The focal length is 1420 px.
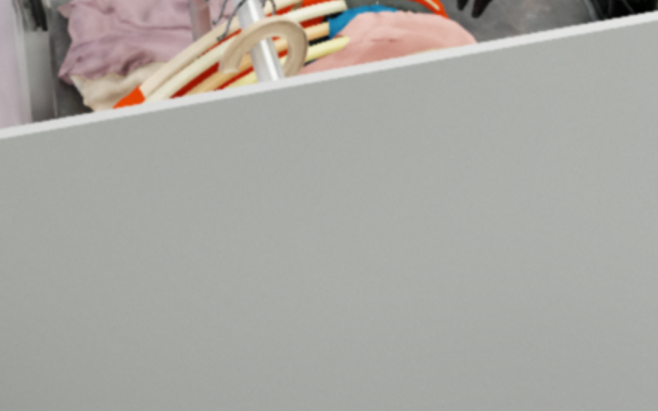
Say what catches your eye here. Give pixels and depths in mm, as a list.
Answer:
- beige hanger [289, 66]: 1156 mm

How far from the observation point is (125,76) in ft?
6.033

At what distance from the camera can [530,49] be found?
55.7 centimetres

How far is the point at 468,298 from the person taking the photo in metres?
0.672

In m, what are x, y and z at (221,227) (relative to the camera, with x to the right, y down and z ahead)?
(-0.045, 0.009, 0.600)

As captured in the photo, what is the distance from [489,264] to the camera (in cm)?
65.5

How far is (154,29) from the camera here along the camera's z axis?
1874mm

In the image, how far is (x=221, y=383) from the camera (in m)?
0.683

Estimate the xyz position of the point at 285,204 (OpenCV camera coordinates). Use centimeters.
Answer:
(-1.8, 0.0, 59.8)

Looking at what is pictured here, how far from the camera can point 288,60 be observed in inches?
45.47

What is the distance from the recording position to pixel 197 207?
58.9 cm
